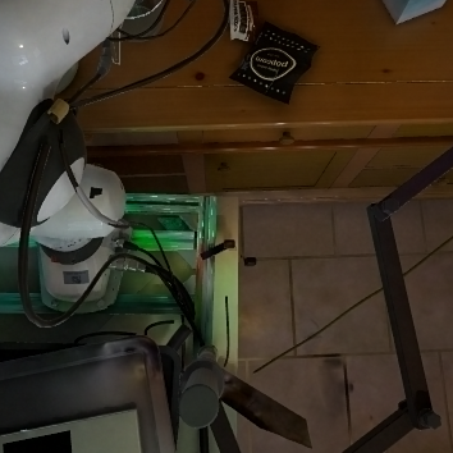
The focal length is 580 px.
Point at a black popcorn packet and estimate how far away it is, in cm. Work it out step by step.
Position in the image: (277, 79)
Edge pixels: (249, 49), (300, 76)
Size in pixels = sqrt((300 - 249)^2 + (76 - 49)^2) = 58 px
Actual size: about 11.6 cm
Depth = focal length * actual size / size in pixels = 580 * 11.6 / 58 = 116.0 cm
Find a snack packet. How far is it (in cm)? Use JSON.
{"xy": [242, 22], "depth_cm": 115.9}
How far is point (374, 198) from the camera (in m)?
1.939
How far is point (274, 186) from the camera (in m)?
1.864
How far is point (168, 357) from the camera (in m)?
0.953
